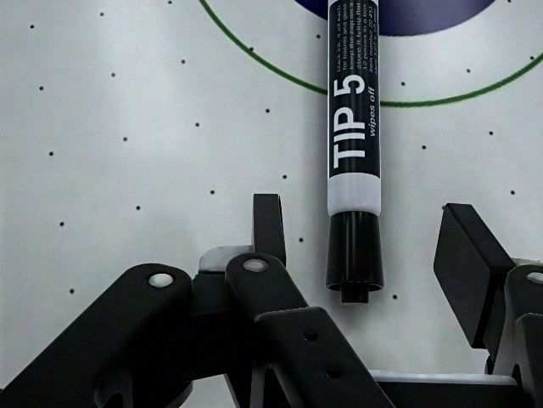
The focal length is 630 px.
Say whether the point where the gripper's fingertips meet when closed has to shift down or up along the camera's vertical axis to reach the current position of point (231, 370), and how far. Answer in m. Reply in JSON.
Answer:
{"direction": "down", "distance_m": 0.027}

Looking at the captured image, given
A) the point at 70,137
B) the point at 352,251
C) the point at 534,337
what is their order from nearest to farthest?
the point at 534,337 → the point at 352,251 → the point at 70,137

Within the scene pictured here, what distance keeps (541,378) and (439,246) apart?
83 millimetres

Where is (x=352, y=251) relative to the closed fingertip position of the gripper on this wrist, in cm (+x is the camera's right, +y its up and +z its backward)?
(0.1, -0.8, -1.7)

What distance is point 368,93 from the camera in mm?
209

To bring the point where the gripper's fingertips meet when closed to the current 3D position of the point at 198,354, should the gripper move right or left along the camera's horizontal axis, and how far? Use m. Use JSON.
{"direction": "left", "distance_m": 0.038}

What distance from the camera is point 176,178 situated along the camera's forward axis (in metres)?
0.22

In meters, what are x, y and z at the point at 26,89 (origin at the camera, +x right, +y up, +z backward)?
(-0.086, 0.040, -0.223)

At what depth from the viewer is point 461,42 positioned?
23.6 centimetres

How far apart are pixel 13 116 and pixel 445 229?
150 mm

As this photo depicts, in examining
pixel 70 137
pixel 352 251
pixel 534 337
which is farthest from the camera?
pixel 70 137

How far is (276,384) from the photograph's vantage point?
10.4 cm

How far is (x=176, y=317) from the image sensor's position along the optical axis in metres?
0.12

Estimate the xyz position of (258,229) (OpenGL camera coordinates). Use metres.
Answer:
(-0.003, -0.006, -0.147)

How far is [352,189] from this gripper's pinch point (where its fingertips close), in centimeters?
2.6

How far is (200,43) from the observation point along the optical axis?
0.23m

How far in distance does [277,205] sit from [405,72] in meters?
0.10

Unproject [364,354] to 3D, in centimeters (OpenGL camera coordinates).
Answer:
(3.0, -4.8, -20.1)

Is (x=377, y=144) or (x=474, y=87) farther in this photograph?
(x=474, y=87)

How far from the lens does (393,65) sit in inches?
9.14

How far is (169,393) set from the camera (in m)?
0.12

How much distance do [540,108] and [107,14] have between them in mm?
163

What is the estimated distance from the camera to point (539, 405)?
88mm

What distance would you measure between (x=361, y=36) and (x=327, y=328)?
139 millimetres

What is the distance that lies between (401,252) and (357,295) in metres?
0.03

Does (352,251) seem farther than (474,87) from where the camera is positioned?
No

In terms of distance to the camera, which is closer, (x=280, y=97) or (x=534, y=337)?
(x=534, y=337)
